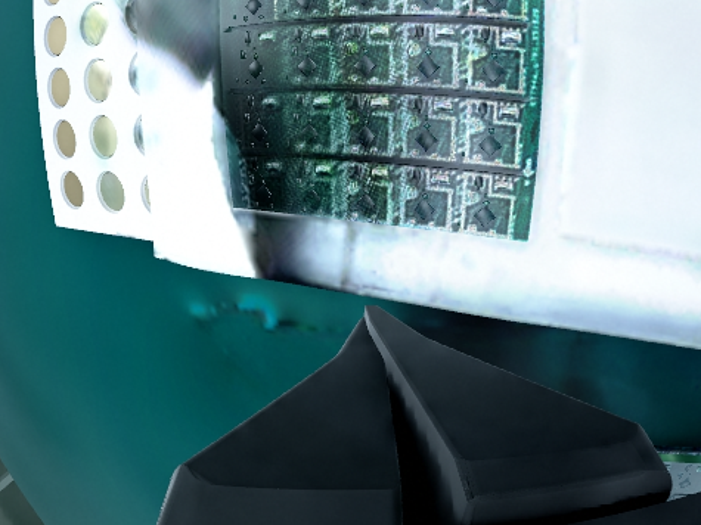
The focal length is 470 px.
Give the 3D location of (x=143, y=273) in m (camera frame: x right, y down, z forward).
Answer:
(-0.116, 0.006, 0.249)

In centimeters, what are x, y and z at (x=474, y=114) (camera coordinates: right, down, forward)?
(3.9, -4.6, 13.9)

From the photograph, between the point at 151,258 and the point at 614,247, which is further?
the point at 151,258

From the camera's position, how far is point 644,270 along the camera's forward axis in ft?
0.453

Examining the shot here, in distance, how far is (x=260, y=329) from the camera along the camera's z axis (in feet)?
0.760

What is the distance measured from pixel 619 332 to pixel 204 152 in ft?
0.564

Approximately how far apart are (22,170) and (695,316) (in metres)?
0.374

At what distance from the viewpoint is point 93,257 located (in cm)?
26.2

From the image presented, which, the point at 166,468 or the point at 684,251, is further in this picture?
the point at 166,468

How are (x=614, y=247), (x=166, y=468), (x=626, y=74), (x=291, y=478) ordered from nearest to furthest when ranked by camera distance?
1. (x=291, y=478)
2. (x=626, y=74)
3. (x=614, y=247)
4. (x=166, y=468)

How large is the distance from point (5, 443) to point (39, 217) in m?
0.461

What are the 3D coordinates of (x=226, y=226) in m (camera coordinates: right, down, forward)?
(-0.052, -0.015, 0.192)

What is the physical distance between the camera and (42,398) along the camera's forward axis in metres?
0.378

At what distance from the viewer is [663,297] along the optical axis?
0.137 m

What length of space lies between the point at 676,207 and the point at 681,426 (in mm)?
111

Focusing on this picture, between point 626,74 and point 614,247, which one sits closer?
point 626,74

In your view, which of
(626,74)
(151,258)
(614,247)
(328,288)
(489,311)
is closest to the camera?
(626,74)

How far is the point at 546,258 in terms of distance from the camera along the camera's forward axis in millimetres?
150

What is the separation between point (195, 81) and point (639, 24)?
0.161 m

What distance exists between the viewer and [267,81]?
6.21 inches

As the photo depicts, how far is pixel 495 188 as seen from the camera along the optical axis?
14.7 cm

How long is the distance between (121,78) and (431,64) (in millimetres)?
140

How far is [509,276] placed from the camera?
156 mm
